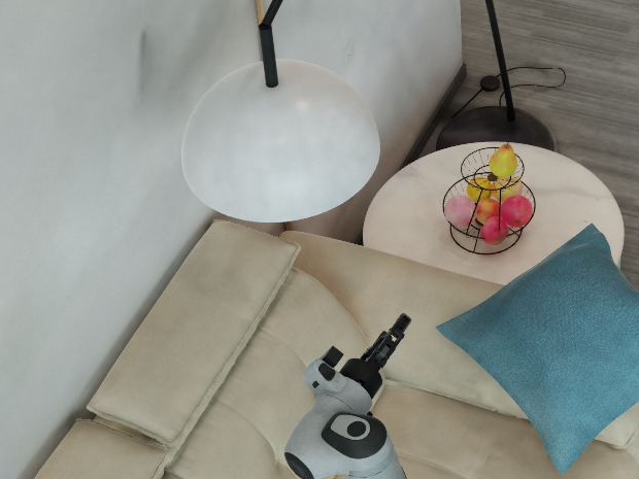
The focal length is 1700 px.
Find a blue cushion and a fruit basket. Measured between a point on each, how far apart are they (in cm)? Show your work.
Blue cushion: pixel (583, 315), depth ≈ 365.9 cm
Fruit basket: pixel (492, 178), depth ≈ 424.3 cm
Offset in the image plane ≈ 31.3 cm
Depth offset = 424.3 - 365.9 = 58.4 cm
Straight-line distance = √(offset in the image plane² + depth offset²) = √(31.3² + 58.4²) = 66.3 cm
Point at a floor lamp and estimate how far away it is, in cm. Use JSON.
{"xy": [315, 137], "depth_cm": 311.8}
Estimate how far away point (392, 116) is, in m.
4.80
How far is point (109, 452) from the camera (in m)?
3.28
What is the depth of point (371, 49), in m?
4.53
